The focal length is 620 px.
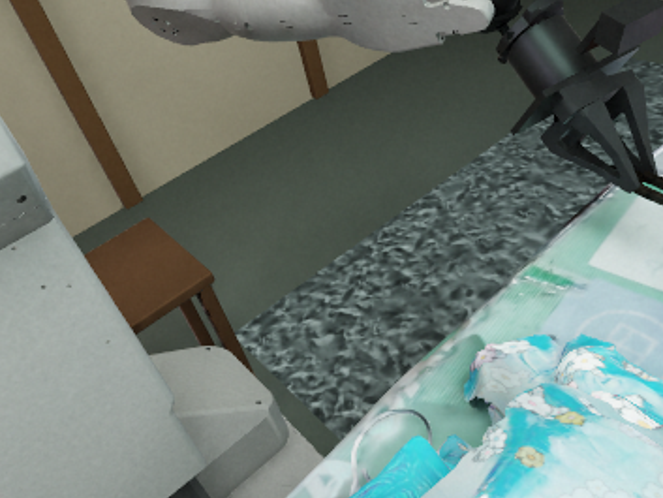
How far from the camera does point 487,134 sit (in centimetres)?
218.7

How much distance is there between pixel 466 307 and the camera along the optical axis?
160.5 centimetres

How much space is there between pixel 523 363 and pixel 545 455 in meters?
0.213

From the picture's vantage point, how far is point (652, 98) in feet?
6.974

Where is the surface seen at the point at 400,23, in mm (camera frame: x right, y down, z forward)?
(65, -211, 576)

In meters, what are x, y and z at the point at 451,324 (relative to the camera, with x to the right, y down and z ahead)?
(0.309, 0.191, 1.574)

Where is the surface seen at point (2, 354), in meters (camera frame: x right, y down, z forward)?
(-0.283, 0.091, 0.542)

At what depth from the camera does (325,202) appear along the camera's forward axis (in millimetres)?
2096

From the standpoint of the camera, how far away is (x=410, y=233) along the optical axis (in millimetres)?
1874

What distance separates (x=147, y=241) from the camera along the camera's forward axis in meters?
1.339

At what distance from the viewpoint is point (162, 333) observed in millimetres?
1790

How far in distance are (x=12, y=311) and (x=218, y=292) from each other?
4.405 ft

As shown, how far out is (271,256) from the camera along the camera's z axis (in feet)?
6.372

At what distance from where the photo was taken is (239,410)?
103.2 cm
